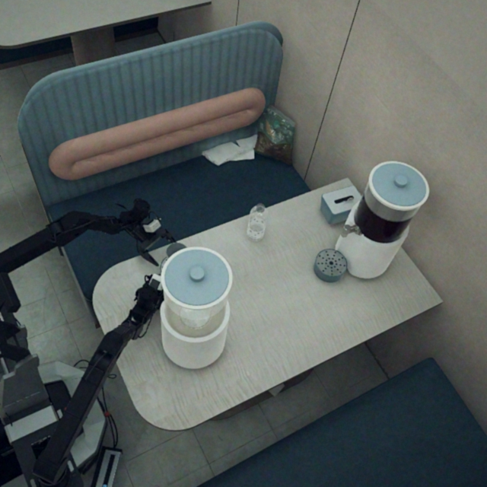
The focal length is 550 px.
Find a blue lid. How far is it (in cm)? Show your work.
Pixel: (402, 184)
Opposite edges: (370, 172), (425, 199)
Apparent size = sqrt((425 - 370)^2 + (199 - 172)^2) = 61 px
True size ≈ 19.0 cm
Distance from the camera = focal length * true size / apparent size = 550 * 19.0 / 61 = 171.3 cm
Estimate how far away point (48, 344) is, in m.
2.537
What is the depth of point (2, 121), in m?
3.252
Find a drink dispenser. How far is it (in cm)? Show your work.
Pixel: (199, 329)
Opposite edges: (161, 328), (226, 332)
Apparent size = sqrt((226 - 161)^2 + (332 - 328)^2) = 65 px
True size ≈ 19.7 cm
Distance from the camera = focal length * true size / apparent size = 550 * 19.7 / 65 = 166.7 cm
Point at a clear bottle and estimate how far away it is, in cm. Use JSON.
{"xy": [259, 229], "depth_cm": 200.4}
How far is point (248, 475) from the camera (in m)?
1.916
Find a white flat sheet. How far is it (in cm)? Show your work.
Pixel: (245, 148)
Opposite edges: (209, 159), (254, 146)
Apparent size = sqrt((254 - 209)^2 + (159 - 146)^2) = 47 px
True size ≈ 24.3 cm
Distance from the camera = focal length * true size / apparent size = 550 * 24.3 / 47 = 284.4 cm
